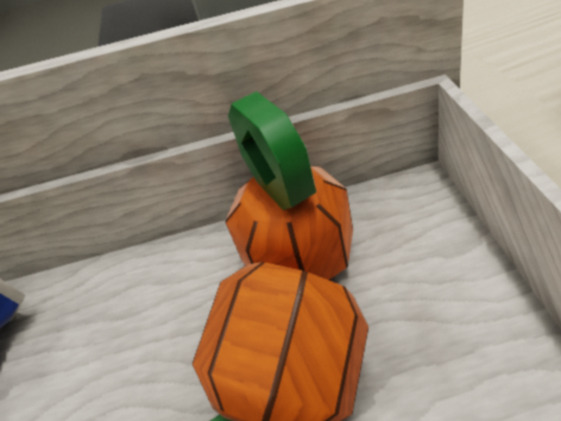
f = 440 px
Point (228, 56) or point (277, 320): which one is nearer the camera?
=> point (277, 320)
From the camera's point of view, how much farther is point (264, 31) than the pumpkin at (297, 350)? (Unit: cm) Just the number.
=> 3
Point (453, 314) and point (123, 206): which is further from the camera?
=> point (123, 206)
Point (448, 10) is how far from the camera? (Unit: cm) Just the number.
=> 11
What is the Euclidean distance between point (448, 10) and point (277, 320)? (Unit: cm) Just the number.
=> 9
How far are the pumpkin at (297, 350) and point (451, 138) from each other? (Unit: cm) Just the number.
=> 8
Are the camera and point (451, 138) separated by more than 20cm? Write 1 for yes and 0 for no.
=> 0
